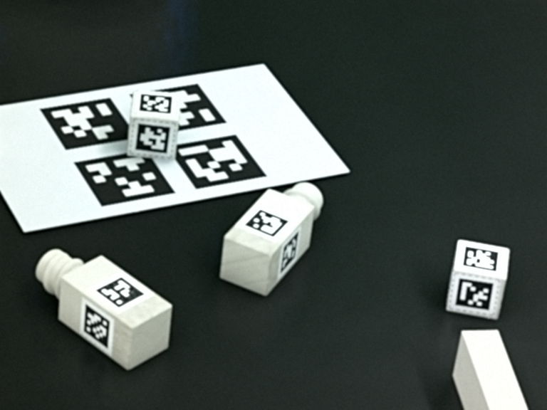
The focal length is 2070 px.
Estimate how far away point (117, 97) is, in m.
1.313
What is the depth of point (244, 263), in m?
1.162
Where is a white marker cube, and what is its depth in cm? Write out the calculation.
Location: (481, 286)
Endpoints: (471, 314), (484, 244)
Size in pixels = sqrt((484 - 471)^2 + (314 - 244)^2) = 71 px
True size ≈ 4.1 cm
Depth = focal length * true size / size in pixels = 2070 * 4.1 / 71 = 119.5 cm
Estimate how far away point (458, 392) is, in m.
1.119
